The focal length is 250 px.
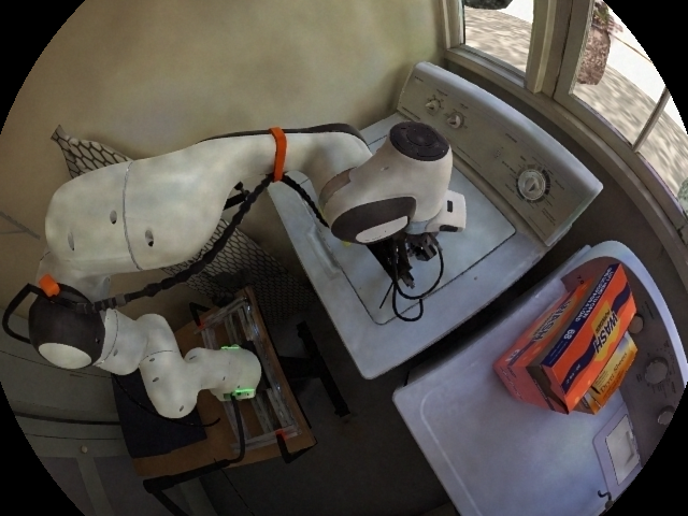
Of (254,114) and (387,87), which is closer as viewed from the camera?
(254,114)

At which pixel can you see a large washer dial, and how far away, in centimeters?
[532,183], 45.2 centimeters

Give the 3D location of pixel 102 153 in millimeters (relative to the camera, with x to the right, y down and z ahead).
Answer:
(-657, -285, 416)

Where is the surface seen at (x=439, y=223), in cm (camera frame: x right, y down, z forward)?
(14.3, -5.3, 35.9)

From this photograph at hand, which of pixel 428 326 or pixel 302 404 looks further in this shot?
pixel 302 404

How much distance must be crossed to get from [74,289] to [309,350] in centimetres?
132.5

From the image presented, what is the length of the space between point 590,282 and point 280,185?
2.896 feet

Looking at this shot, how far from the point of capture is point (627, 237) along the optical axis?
40.4cm

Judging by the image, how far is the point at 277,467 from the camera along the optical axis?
1199mm

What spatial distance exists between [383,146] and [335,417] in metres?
1.47

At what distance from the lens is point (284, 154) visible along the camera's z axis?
11.47 inches

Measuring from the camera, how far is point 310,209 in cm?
72.9

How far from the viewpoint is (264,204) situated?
96.1 centimetres

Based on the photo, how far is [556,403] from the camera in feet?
0.75

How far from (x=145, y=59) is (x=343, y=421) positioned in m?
1.78

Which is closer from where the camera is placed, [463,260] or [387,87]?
[463,260]

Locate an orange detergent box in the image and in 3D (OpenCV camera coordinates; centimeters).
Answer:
(543,377), at (28.1, 16.9, 24.8)

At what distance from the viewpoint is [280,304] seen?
140.9cm

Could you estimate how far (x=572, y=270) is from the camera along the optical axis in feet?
1.39
